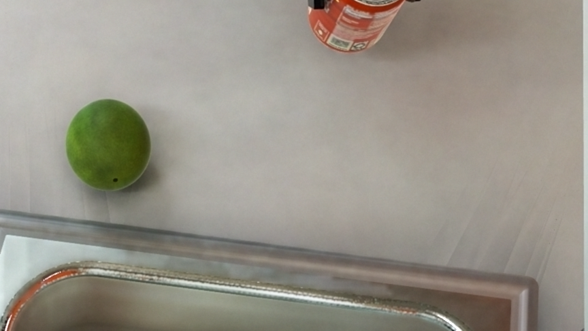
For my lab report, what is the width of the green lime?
0.056 m or so.
